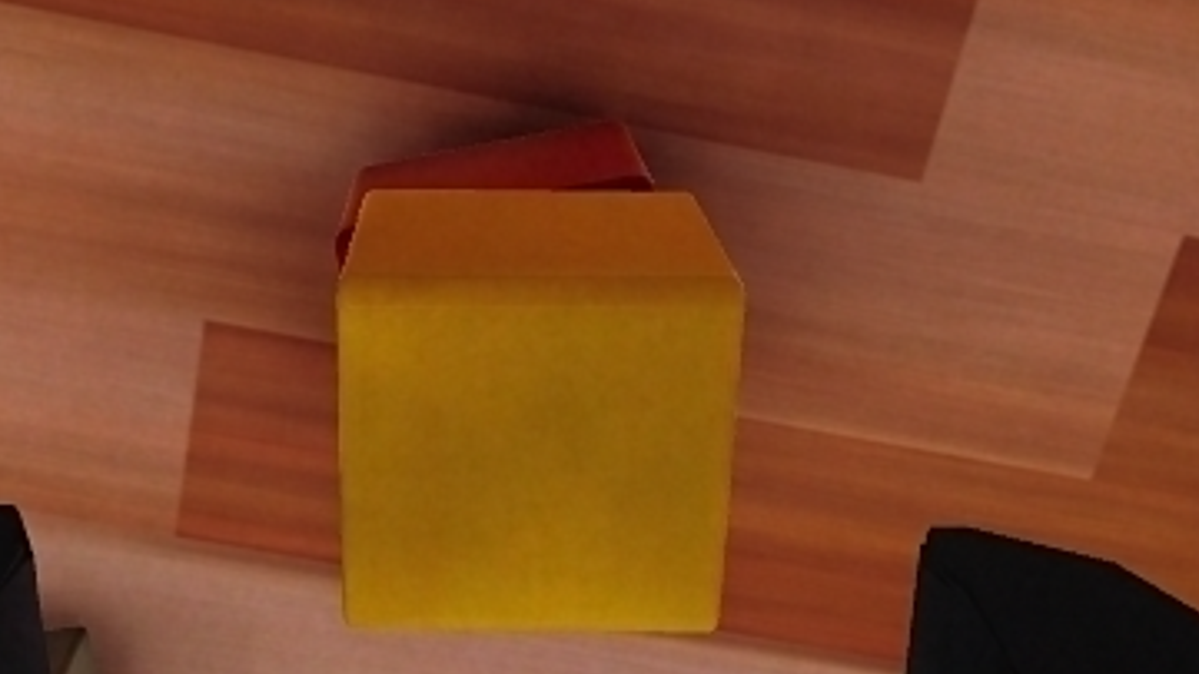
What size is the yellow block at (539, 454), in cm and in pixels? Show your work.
Physical span: about 3.8 cm
Endpoints: (539, 189), (539, 630)
Span in the image = 630 - 189 = 441 px
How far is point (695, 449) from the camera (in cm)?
11.1
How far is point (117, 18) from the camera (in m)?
0.158
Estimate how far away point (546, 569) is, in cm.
11.5
